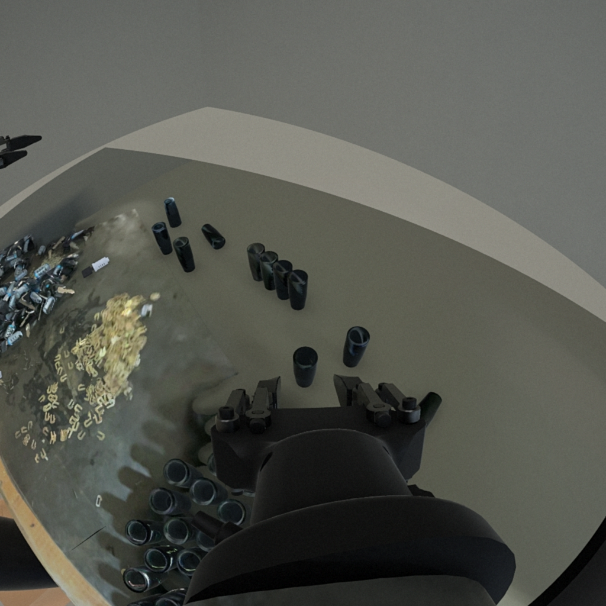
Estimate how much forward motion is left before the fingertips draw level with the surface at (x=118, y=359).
3.7 in.
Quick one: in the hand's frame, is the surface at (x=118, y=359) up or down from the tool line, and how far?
0.5 in down.
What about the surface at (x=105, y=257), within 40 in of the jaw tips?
Yes.
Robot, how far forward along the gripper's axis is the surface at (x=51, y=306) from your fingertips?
5.9 in.
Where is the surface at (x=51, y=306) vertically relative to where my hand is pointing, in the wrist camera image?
2.0 in up.
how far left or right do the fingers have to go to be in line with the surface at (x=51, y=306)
16.2 in to the left.
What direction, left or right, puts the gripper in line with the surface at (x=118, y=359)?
Left.
